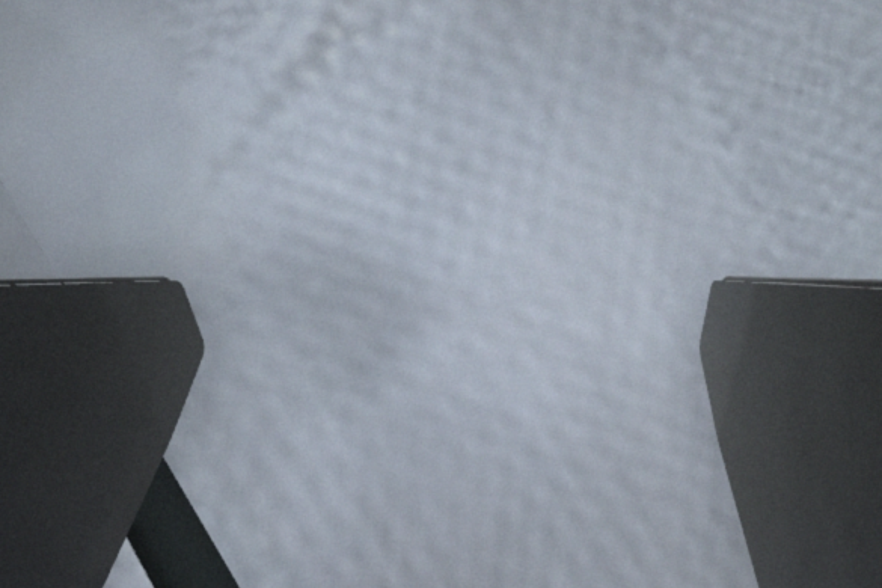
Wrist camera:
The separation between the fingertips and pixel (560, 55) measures 0.06 m.
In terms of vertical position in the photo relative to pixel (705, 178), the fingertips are further down.
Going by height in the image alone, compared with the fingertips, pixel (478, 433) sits lower.
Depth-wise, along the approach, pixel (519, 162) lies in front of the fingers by 0.04 m.
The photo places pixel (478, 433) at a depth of 0.13 m.
